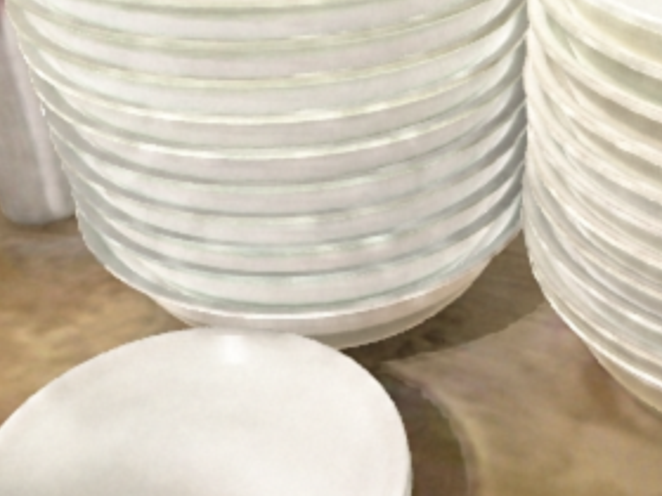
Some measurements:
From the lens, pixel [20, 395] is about 403 millimeters away.
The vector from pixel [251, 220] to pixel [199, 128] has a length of 32 millimeters.
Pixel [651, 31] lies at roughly 239 millimeters from the camera.
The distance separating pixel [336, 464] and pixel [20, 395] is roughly 146 millimeters.
